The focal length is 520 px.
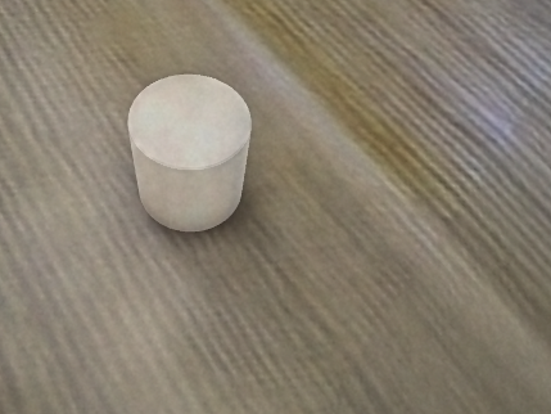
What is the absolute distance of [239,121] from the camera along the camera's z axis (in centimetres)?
12.2

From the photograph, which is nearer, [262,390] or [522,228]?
[262,390]

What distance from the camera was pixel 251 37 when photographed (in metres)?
0.181

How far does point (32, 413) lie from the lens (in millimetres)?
113

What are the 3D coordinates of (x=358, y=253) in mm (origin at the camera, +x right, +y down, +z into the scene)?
(23, 13, 144)

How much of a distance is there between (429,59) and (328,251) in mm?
88

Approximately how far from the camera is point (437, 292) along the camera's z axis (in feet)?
0.464

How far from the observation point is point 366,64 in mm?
181

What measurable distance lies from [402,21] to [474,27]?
0.028 m

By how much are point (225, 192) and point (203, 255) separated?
0.020 meters

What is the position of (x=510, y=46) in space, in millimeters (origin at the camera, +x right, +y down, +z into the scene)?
(87, -59, 196)

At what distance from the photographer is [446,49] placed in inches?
7.51

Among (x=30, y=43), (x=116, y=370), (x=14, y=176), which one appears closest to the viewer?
(x=116, y=370)

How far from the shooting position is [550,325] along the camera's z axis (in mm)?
141

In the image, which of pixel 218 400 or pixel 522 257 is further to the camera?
pixel 522 257

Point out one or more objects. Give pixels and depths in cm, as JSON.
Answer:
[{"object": "short wooden cylinder", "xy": [197, 117], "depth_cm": 12.1}]

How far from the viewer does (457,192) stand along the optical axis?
15.9 cm
